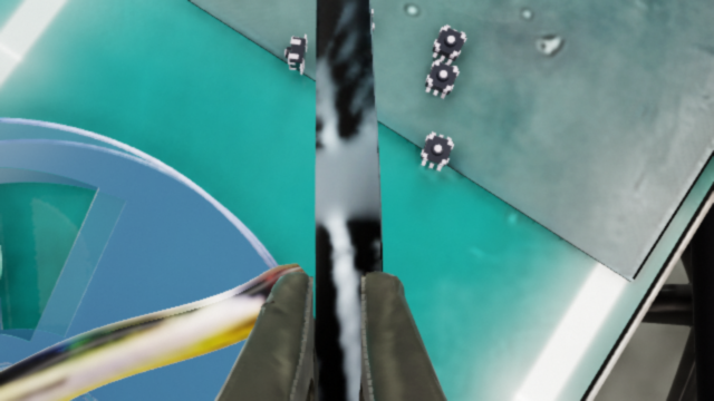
Tell me the distance between pixel (x=595, y=33) and pixel (x=276, y=36).
Options: 9.7 centimetres | 19.5 centimetres | 13.8 centimetres | 27.6 centimetres
9.7 centimetres
From the camera's point of view, which is nearer: pixel (x=674, y=290) or pixel (x=491, y=1)?
Options: pixel (x=491, y=1) | pixel (x=674, y=290)
pixel (x=491, y=1)
So is pixel (x=595, y=33) further from the camera than 50 centimetres, would you say?
Options: No | Yes
No
